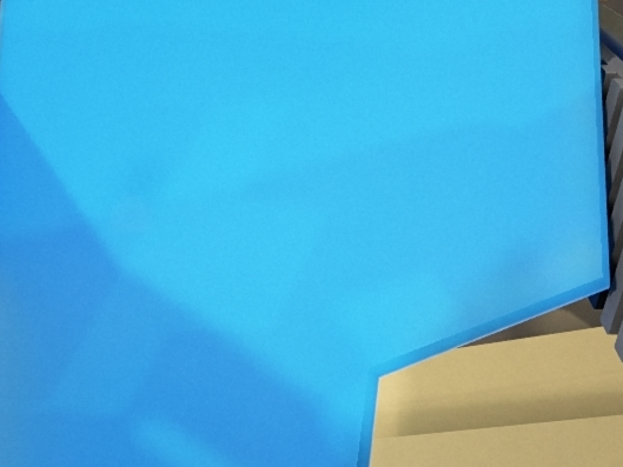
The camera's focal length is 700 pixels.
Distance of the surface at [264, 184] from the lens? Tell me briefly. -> From where the picture was taken, the surface at [264, 184] is about 6.9 centimetres away.
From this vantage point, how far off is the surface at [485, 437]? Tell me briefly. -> Relative to the camera, the surface at [485, 437] sits at a depth of 19.5 centimetres.
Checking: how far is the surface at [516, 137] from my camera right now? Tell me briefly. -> Seen from the camera, the surface at [516, 137] lies at a depth of 7.1 centimetres.
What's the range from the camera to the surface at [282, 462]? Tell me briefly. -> The surface at [282, 462] lies at roughly 6.4 centimetres from the camera.
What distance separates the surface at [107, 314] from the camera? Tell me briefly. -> The surface at [107, 314] appears at a camera distance of 6.7 centimetres.
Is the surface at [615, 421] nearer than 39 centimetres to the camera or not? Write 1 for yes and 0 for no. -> 1
